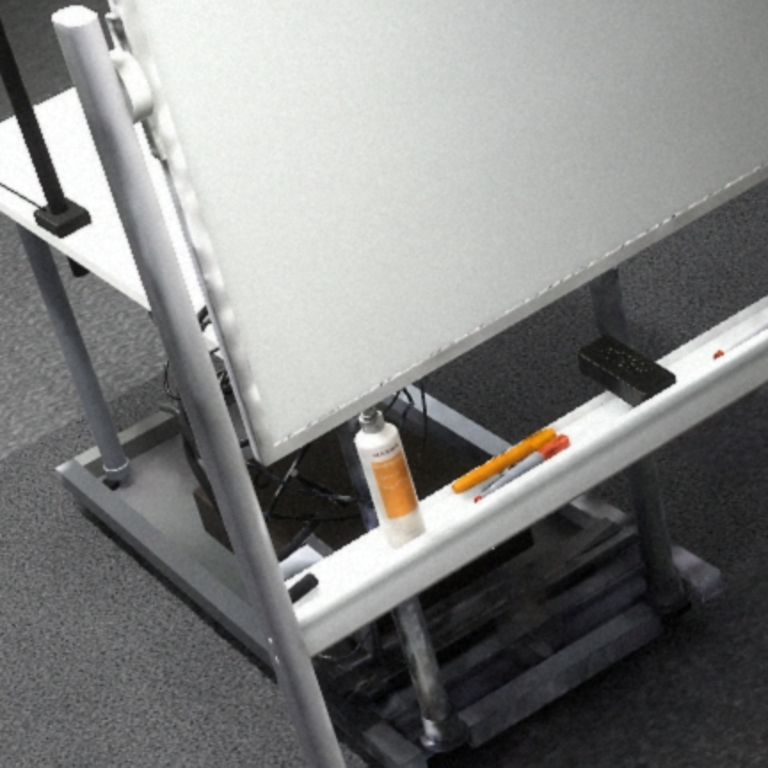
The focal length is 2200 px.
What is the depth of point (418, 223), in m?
2.27
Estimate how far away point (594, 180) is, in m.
2.35
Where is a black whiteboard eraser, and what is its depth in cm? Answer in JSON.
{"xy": [616, 358], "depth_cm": 257.5}
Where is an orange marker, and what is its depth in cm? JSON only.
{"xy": [505, 463], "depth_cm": 251.4}
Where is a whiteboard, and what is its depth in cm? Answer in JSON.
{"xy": [427, 175], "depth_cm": 225.0}
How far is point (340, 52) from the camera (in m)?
2.15
